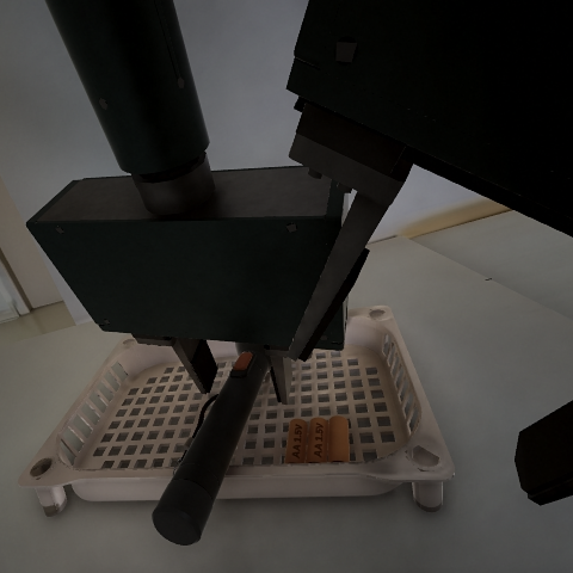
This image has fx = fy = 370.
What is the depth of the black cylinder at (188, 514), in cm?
19.2
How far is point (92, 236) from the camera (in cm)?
17.5
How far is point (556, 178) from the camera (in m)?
0.066
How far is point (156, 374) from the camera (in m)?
0.385
